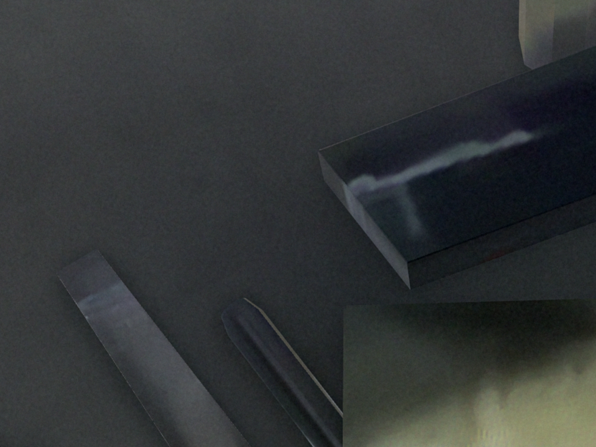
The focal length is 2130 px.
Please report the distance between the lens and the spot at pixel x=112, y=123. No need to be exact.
57 centimetres
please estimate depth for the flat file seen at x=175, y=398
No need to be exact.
54 centimetres
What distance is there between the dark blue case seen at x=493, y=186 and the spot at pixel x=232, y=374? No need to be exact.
8 centimetres
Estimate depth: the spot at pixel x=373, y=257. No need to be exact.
55 centimetres
